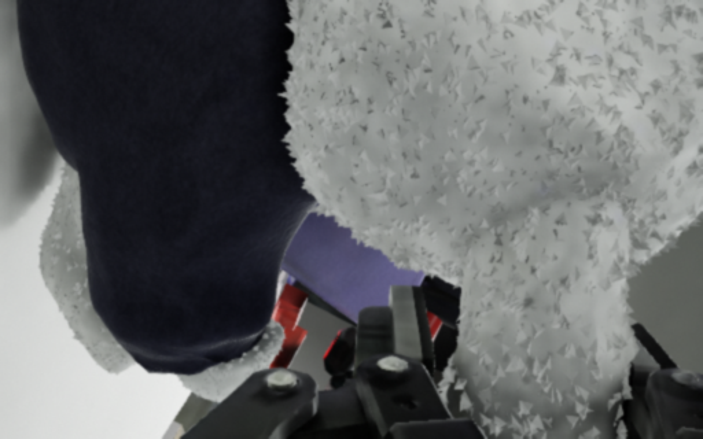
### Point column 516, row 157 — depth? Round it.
Approx. 0.13 metres.

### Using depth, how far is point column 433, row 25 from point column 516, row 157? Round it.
Approx. 0.03 metres.

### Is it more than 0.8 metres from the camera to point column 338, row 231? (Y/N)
Y.

